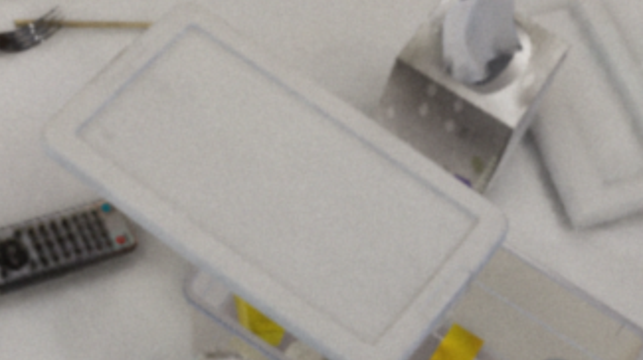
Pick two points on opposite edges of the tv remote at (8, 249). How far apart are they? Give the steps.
Real span ≈ 5.4 cm
Opposite edges: (2, 227), (20, 290)
Span in pixels = √((20 - 2)² + (290 - 227)²) = 66 px
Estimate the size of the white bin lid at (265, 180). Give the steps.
Real span ≈ 33.9 cm
Opposite edges: (102, 67), (452, 310)
Span in pixels = √((452 - 102)² + (310 - 67)²) = 426 px
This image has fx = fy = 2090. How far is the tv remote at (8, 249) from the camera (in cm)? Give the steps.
Distance from the camera = focal length × real span / span in pixels = 2090 × 5.4 / 66 = 171.0 cm
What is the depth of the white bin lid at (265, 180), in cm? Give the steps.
Distance from the camera = focal length × real span / span in pixels = 2090 × 33.9 / 426 = 166.3 cm
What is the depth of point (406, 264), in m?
1.610
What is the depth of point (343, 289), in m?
1.585
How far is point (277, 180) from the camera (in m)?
1.637
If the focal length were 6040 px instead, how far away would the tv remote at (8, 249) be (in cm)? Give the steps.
Distance from the camera = focal length × real span / span in pixels = 6040 × 5.4 / 66 = 494.2 cm
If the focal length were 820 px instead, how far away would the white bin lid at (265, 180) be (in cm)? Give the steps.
Distance from the camera = focal length × real span / span in pixels = 820 × 33.9 / 426 = 65.3 cm
